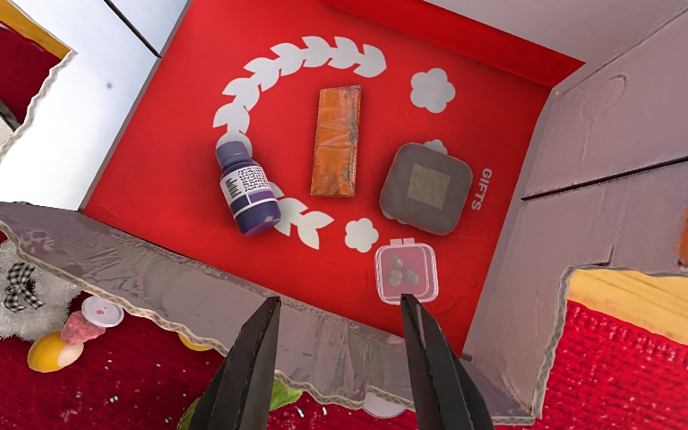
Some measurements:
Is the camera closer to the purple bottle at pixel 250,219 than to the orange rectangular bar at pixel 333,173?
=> Yep
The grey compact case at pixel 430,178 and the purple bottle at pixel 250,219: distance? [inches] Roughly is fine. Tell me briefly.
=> 4 in
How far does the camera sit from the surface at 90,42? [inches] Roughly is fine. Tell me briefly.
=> 6 in or so.
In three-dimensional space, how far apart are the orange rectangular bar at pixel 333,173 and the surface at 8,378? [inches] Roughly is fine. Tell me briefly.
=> It's about 10 in.
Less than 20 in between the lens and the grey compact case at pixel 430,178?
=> Yep
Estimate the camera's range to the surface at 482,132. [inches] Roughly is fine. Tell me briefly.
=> Approximately 8 in.
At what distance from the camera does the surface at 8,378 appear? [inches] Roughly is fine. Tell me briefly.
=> 7 in or so.
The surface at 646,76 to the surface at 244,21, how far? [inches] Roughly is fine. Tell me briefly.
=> Best guess: 10 in.
